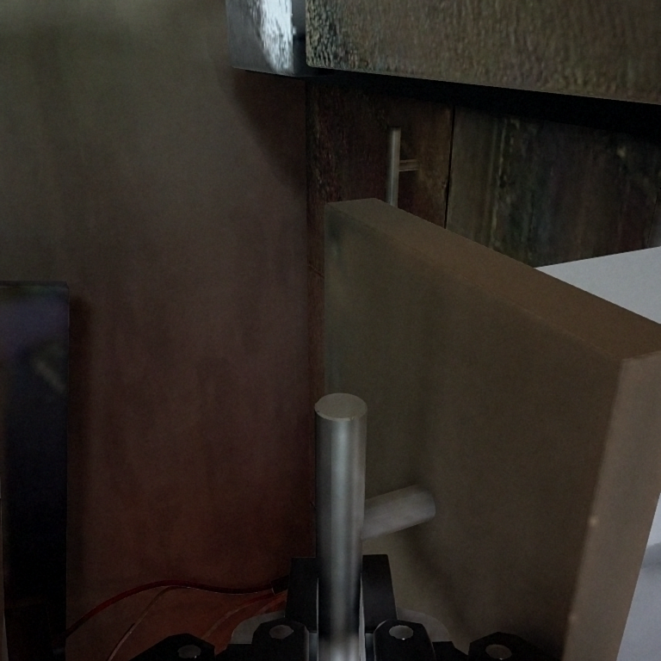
How distant is pixel x=552, y=190 from pixel x=432, y=506? Report lengths in inches. Just the number. Answer: 13.8
Seen from the camera, which is farther off, pixel x=432, y=506 or pixel x=414, y=208? Answer: pixel x=414, y=208
How much is the distance from pixel x=391, y=490 to pixel x=638, y=530? Report lengths in inches. Just the number. Answer: 3.1
How much distance separates the camera from pixel x=552, y=190? Report lengths in inches. Just the number. Answer: 18.1
